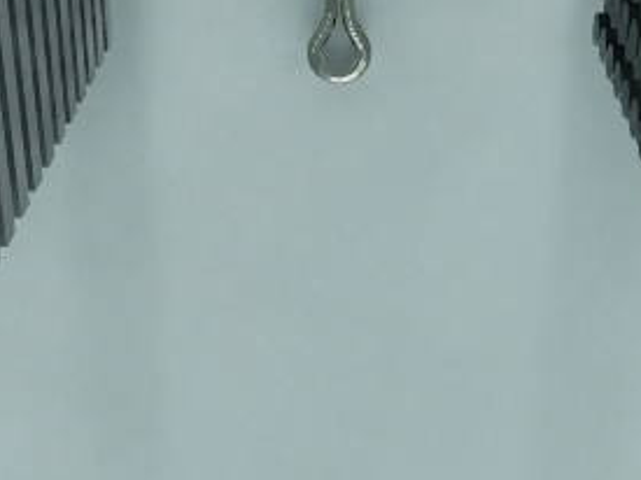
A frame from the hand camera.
What is the distance between the camera and the spot at (129, 315) (inches)? Round it. Digits only. -> 6
The spot at (576, 362) to the spot at (161, 369), how far (inches)? Round it. Digits only. -> 2
Using depth, how far is the spot at (166, 427) from the spot at (623, 64) (inches)? Round it. Digits only. -> 3
Say the depth of the spot at (161, 369). [inches] Round it. Digits only. -> 6
I need to know: is the spot at (623, 64) nearer the camera than the spot at (576, 362) is? -> Yes.
How far into the scene is the spot at (138, 68), counting from the camera (inches)? Round it. Digits only. -> 6
